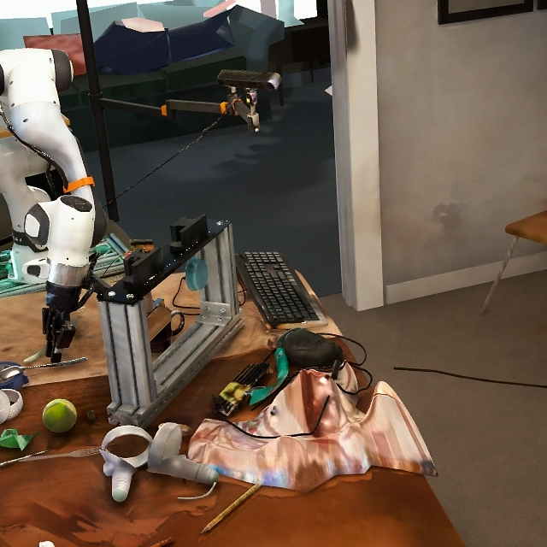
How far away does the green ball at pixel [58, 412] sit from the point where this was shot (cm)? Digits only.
183
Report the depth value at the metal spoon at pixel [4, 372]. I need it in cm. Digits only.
203
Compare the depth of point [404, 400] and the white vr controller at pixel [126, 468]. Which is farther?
point [404, 400]
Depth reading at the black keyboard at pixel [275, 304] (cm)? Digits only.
226
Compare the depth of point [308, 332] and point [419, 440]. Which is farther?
point [308, 332]
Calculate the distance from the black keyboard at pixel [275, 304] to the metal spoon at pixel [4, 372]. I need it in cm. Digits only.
64
